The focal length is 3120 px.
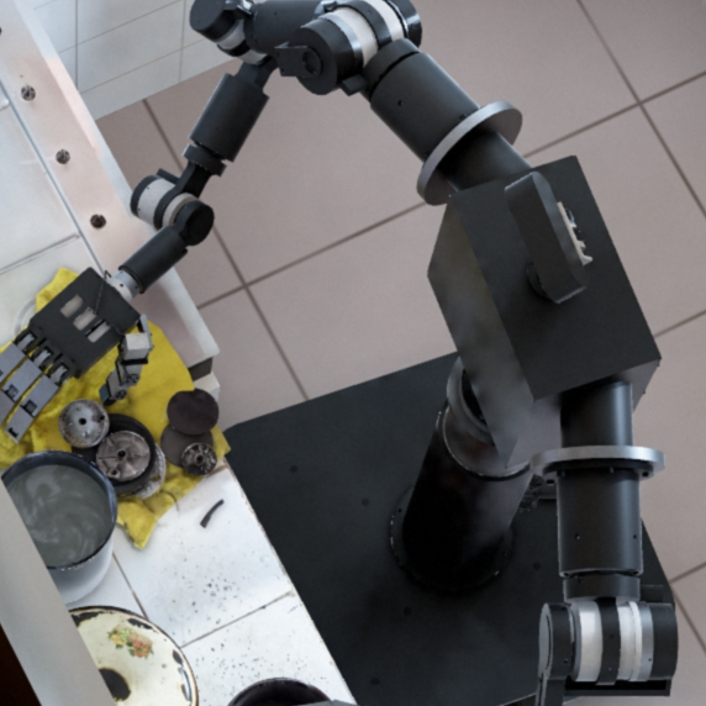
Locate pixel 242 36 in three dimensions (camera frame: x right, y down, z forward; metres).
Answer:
(-0.152, -0.437, 4.308)

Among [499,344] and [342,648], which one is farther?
[342,648]

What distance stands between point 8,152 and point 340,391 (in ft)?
2.385

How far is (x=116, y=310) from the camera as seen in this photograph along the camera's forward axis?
4.267m

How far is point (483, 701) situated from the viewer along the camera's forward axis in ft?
15.847

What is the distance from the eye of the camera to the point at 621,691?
3.835 m

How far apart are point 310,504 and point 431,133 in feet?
3.595

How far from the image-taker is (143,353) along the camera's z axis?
4.264 meters

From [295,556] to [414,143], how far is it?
3.558 ft

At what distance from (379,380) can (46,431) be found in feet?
2.492

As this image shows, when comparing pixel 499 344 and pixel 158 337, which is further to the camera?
pixel 158 337

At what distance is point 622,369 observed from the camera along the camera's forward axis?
12.507 feet

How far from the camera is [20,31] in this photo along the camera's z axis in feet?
15.198

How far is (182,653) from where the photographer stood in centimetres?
421.4

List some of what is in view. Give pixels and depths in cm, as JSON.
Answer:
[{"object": "black burner cap", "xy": [186, 409], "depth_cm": 445.3}]

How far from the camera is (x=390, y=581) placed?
4882 millimetres

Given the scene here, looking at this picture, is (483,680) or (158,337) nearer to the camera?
(158,337)

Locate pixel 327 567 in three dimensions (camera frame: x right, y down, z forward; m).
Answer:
(-0.040, 0.335, 4.882)
